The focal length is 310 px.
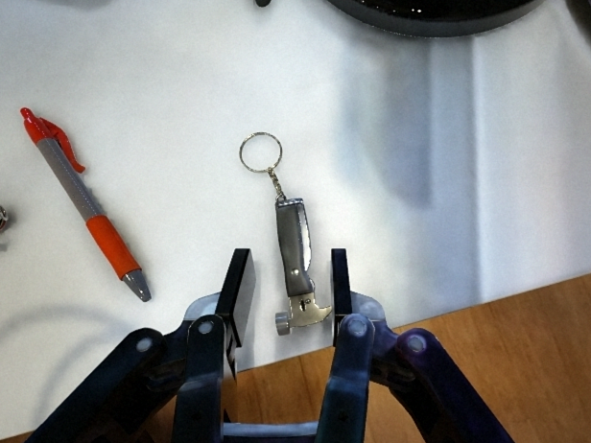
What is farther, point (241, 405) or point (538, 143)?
point (241, 405)

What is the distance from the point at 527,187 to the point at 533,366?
888 mm

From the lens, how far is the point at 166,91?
0.21m

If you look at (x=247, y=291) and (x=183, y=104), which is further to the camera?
(x=183, y=104)

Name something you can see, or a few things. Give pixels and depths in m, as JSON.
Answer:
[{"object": "hammer multitool", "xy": [300, 313], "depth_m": 0.156}]

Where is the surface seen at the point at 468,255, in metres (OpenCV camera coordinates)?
(0.095, 0.019, 0.164)

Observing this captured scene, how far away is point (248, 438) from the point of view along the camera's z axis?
0.08 metres

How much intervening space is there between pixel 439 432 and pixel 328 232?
10.8 centimetres

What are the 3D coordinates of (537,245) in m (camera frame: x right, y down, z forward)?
(0.133, 0.013, 0.161)

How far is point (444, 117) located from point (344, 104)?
6.0 centimetres

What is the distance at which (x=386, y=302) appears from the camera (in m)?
0.16

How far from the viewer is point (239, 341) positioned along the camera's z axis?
12.3cm

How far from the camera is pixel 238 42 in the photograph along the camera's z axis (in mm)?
211

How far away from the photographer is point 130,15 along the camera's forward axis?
0.22 m

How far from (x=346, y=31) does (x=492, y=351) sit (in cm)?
90.8

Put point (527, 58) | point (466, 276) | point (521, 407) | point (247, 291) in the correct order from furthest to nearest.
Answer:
point (521, 407), point (527, 58), point (466, 276), point (247, 291)

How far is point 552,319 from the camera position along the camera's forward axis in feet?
2.61

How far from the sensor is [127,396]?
10.5cm
